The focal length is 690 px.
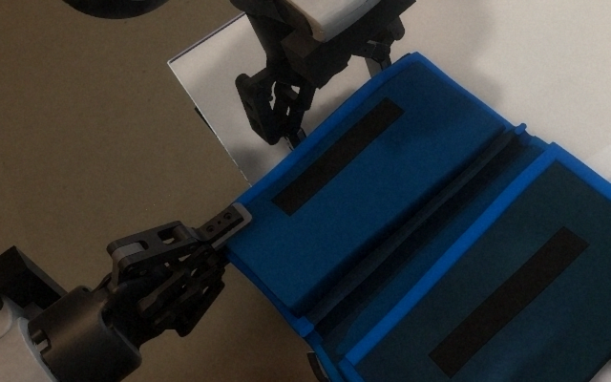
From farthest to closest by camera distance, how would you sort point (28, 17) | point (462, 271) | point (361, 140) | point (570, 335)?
point (28, 17) > point (361, 140) > point (462, 271) > point (570, 335)

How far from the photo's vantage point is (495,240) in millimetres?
488

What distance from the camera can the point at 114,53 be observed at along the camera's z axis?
1.870m

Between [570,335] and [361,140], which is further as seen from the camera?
[361,140]

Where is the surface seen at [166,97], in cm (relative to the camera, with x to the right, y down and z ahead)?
(-34.7, -23.3, 173.3)

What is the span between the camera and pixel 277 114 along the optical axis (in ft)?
1.844

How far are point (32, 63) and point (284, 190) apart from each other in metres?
1.635

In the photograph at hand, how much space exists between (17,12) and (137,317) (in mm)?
1851

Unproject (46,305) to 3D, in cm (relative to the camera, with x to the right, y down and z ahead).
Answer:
(-20.0, 8.8, 53.5)

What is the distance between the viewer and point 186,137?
64.98 inches

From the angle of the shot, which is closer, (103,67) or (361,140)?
(361,140)

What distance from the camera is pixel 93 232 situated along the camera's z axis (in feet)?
5.201

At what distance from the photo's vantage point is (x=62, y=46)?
6.385 feet

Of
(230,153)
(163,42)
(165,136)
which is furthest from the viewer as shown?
(163,42)

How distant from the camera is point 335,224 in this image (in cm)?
51.3

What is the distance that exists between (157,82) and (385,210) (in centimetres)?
136.2

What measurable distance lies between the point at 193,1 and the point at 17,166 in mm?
635

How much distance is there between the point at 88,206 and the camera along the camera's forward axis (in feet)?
5.339

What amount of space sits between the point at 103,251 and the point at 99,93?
18.78 inches

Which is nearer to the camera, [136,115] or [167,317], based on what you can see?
[167,317]

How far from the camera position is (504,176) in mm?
526

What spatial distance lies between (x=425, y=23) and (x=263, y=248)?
0.275m

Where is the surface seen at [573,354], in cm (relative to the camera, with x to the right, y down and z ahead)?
(16.8, 10.3, 43.6)
